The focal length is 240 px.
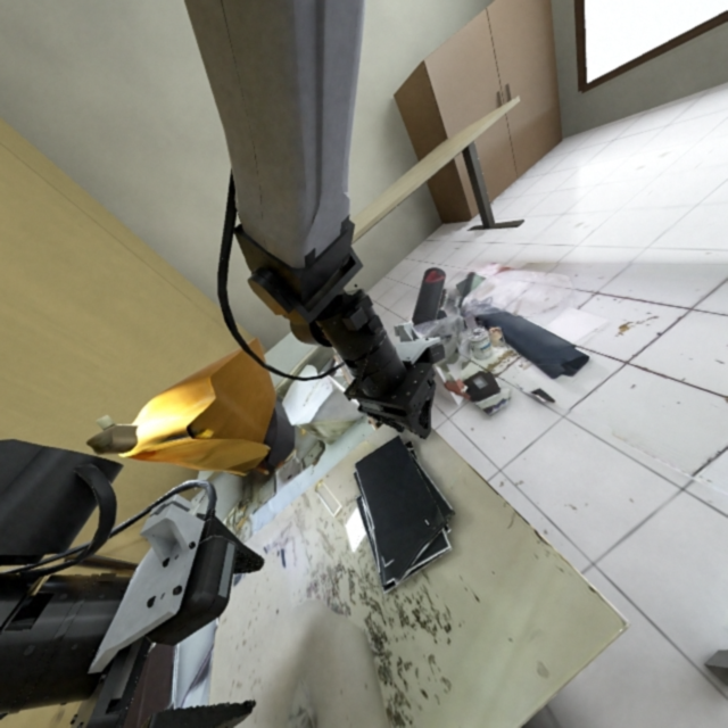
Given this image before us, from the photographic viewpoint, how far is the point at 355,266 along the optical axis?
22.0cm

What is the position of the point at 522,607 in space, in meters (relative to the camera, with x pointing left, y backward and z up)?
(-0.122, -0.183, -0.188)

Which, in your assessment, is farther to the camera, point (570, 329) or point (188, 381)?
point (570, 329)

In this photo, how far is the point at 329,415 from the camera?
40.3cm

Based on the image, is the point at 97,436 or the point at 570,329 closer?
the point at 97,436

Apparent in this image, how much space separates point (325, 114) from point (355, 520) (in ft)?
1.181

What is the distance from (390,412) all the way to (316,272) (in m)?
0.161

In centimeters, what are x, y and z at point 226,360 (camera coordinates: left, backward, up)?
(22.7, -39.4, 0.7)

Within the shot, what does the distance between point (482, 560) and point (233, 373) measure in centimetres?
40.6

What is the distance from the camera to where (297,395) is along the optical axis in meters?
0.427

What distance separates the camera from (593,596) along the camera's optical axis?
16.9cm

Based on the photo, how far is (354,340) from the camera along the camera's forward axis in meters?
0.224

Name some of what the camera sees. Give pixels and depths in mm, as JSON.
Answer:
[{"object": "black rectangular panels", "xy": [400, 512], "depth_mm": 264}, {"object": "dark fabric roll", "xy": [513, 330], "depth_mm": 1180}]

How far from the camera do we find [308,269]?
0.543ft

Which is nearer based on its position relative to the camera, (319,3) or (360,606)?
(319,3)

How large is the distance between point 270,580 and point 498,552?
0.284 meters

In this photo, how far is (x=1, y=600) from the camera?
13.6 cm

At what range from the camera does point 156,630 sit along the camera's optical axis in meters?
0.133
